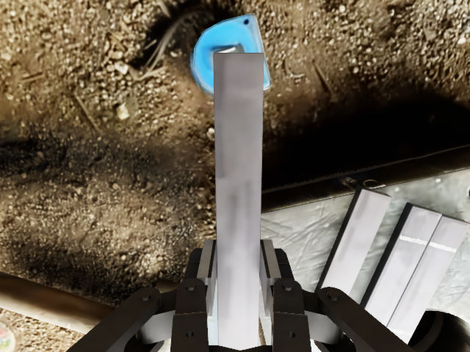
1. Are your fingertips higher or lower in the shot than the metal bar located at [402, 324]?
Higher.
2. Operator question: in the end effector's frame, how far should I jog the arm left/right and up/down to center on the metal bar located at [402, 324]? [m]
Right: 0.140 m / down: 0.102 m.
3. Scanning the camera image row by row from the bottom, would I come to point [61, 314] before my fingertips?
Yes.
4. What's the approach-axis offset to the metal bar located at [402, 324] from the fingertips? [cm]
About 5.6 cm.
